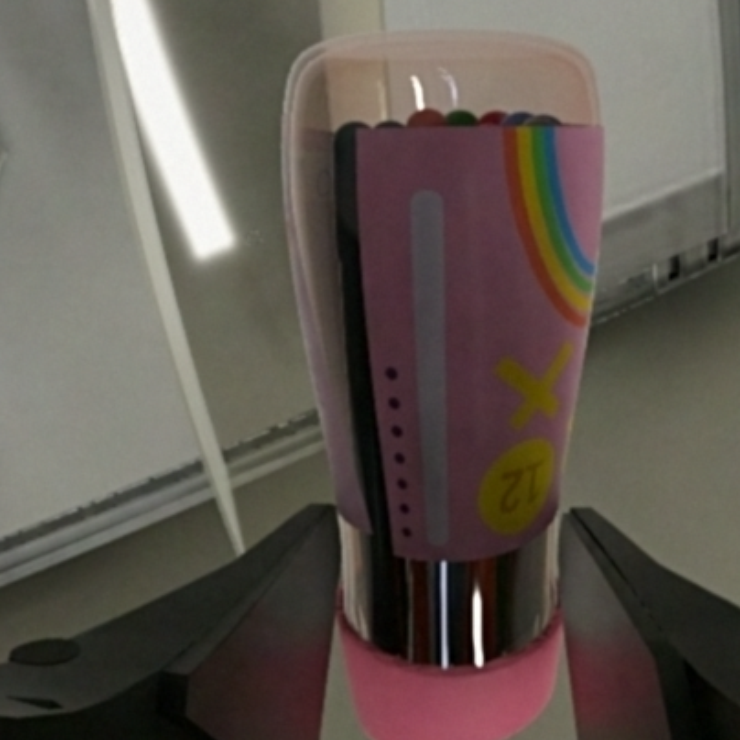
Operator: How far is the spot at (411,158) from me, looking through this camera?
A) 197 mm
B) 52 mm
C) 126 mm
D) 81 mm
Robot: D
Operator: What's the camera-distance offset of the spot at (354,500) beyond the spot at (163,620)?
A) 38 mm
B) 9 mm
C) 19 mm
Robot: A
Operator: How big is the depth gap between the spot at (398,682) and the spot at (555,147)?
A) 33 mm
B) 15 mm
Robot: A
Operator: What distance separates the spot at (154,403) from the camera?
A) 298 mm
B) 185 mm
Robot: A
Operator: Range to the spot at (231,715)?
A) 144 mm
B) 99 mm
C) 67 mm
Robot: C
